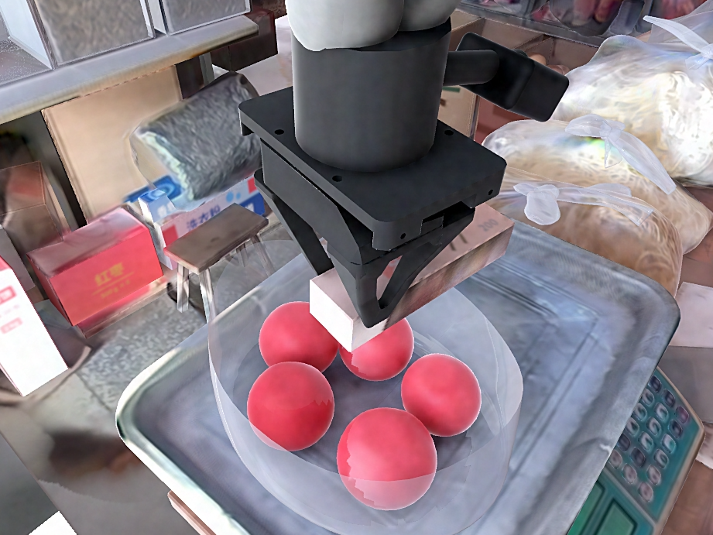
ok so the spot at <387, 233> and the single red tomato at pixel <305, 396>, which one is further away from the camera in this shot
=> the single red tomato at pixel <305, 396>
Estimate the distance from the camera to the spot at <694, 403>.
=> That's 21.1 in.
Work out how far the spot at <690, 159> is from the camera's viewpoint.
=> Looks like 30.9 in.
